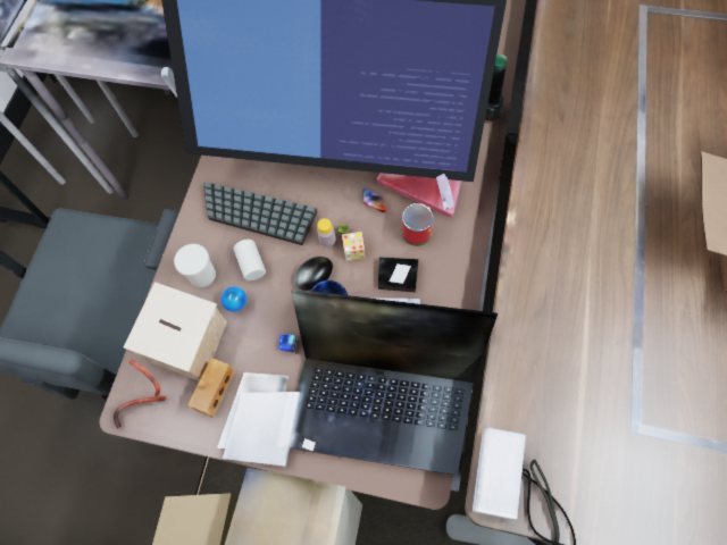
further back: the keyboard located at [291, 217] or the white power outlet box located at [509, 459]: keyboard
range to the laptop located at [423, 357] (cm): 121
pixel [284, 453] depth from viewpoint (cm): 118
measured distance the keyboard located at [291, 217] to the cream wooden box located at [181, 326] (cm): 37
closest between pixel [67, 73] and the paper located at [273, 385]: paper located at [273, 385]
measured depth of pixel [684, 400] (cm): 110
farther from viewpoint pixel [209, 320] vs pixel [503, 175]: pixel [503, 175]
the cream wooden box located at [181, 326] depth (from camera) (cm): 121
